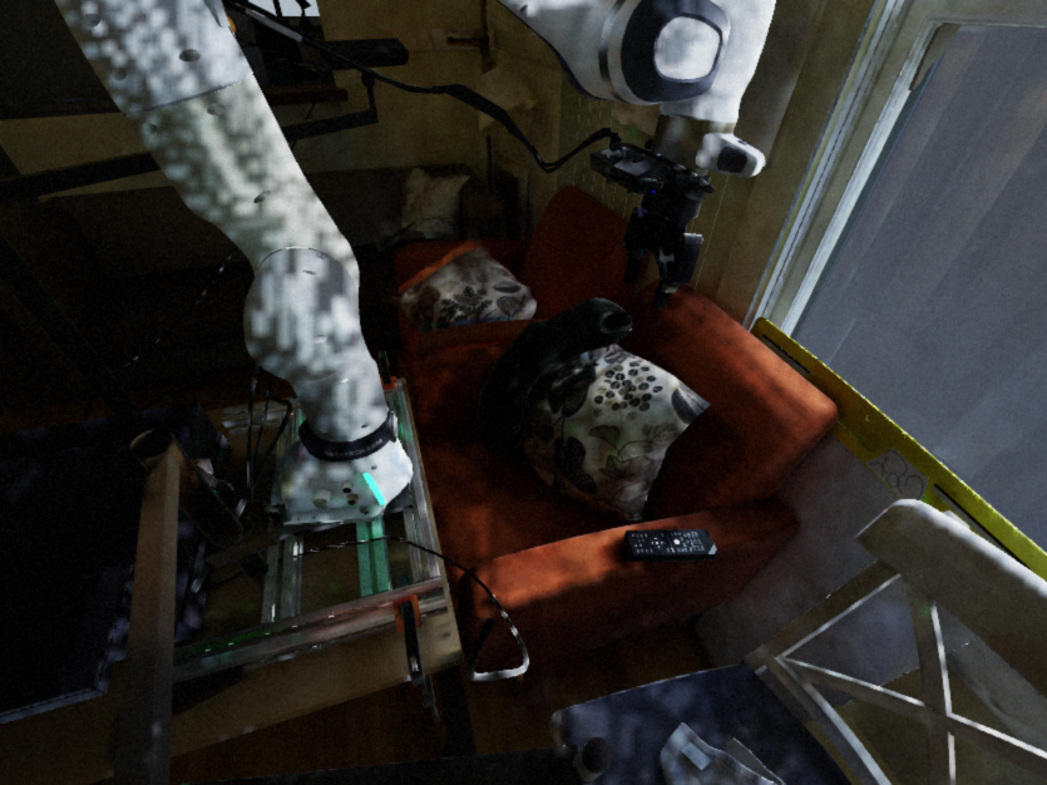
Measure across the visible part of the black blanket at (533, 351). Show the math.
True size ≈ 14.1 cm
Edge pixels: (519, 334), (558, 381)
Size in pixels = √((558 - 519)² + (381 - 334)²) = 61 px
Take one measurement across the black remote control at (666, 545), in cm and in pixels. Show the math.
True size ≈ 16.2 cm
Edge pixels: (626, 545), (714, 545)
Size in pixels = 714 - 626 = 88 px
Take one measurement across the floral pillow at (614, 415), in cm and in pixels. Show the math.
True size ≈ 37.9 cm
Edge pixels: (566, 495), (648, 361)
Size in pixels = √((648 - 566)² + (495 - 361)²) = 157 px
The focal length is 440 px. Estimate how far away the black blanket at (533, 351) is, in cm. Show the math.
Depth = focal length · true size / size in pixels = 440 · 14.1 / 61 = 101.7 cm
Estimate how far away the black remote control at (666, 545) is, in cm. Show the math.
Depth = focal length · true size / size in pixels = 440 · 16.2 / 88 = 81.0 cm
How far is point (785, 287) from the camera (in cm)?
96.5
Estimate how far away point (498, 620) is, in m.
0.765
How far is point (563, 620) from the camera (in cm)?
85.9
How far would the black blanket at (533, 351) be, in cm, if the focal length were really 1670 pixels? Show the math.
Depth = focal length · true size / size in pixels = 1670 · 14.1 / 61 = 386.0 cm
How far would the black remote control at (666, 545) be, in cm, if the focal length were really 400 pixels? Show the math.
Depth = focal length · true size / size in pixels = 400 · 16.2 / 88 = 73.6 cm
